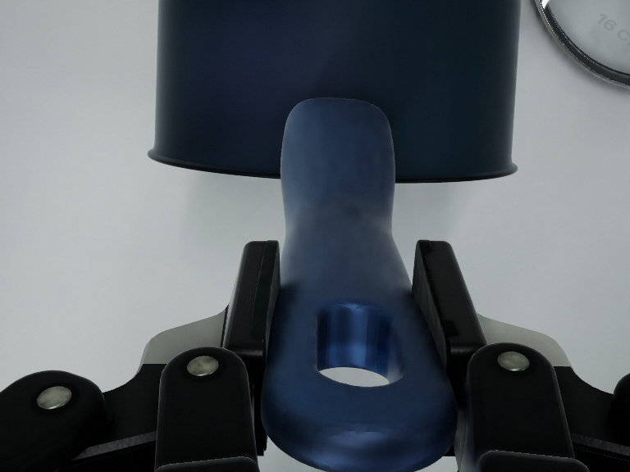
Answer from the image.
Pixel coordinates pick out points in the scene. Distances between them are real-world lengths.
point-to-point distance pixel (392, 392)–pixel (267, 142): 0.176 metres
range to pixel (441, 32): 0.258 metres
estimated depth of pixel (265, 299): 0.117 metres
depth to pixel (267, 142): 0.261 metres
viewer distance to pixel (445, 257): 0.130 metres
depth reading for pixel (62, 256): 0.487 metres
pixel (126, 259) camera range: 0.488 metres
